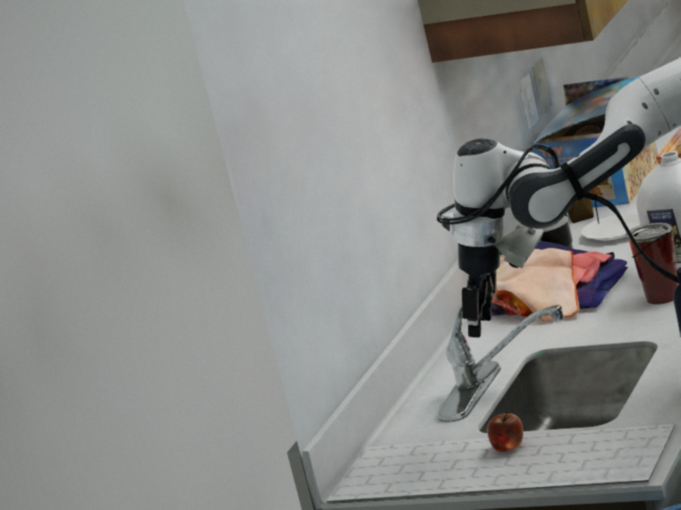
How far is the white brick pattern mat at (583, 468) from where the picture was taken in m?

~4.26 meters

How far is the red apple at (503, 425) from where the picture was taken in m?

~4.38 meters

How far is the chrome faucet at (458, 344) from where the picture was taken in m?

~4.67 meters

